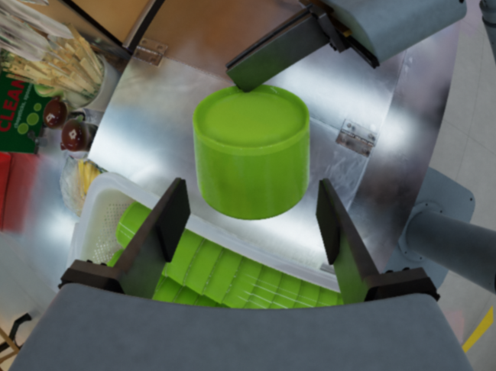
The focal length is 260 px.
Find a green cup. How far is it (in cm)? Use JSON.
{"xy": [244, 145], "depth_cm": 18.3}
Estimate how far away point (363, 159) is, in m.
0.390
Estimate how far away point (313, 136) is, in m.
0.394
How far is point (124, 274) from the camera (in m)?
0.088
